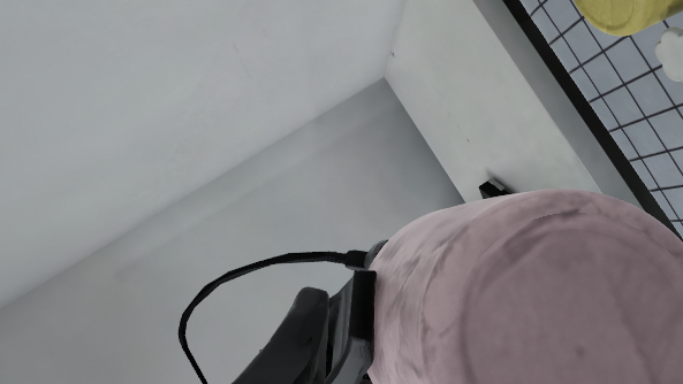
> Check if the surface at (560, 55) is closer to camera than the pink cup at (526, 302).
No
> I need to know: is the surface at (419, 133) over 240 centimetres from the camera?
No
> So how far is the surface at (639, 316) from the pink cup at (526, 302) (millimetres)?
~21 millimetres
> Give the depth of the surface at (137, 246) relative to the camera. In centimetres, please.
~127.3 centimetres
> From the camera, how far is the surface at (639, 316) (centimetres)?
~10.5 centimetres
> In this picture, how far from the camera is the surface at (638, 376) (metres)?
~0.103 metres
